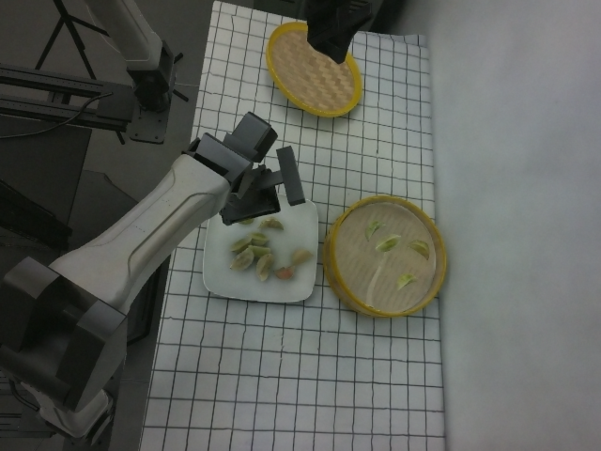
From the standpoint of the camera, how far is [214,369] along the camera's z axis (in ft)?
2.26

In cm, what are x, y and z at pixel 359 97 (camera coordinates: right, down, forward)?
(14.7, -32.2, 89.8)

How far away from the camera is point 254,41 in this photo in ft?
2.98

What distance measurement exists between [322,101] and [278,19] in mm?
277

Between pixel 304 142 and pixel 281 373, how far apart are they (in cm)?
51.8

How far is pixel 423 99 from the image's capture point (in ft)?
3.17

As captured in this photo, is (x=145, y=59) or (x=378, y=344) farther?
(x=378, y=344)

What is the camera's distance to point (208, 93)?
0.84m

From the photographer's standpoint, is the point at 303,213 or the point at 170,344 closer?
the point at 170,344

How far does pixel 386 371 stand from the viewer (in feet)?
2.47

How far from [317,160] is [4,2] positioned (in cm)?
177.0

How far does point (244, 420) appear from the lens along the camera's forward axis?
0.68 m

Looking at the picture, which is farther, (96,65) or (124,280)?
(96,65)

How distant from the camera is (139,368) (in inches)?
52.05

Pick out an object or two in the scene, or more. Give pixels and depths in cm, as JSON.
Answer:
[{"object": "beige dumpling", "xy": [265, 264], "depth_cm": 73.1}, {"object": "round steamer basket", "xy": [331, 272], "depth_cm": 74.6}]

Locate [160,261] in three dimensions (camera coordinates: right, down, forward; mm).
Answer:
(-140, 36, 358)

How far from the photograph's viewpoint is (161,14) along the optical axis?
5.722 ft

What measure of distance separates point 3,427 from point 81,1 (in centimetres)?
183.5
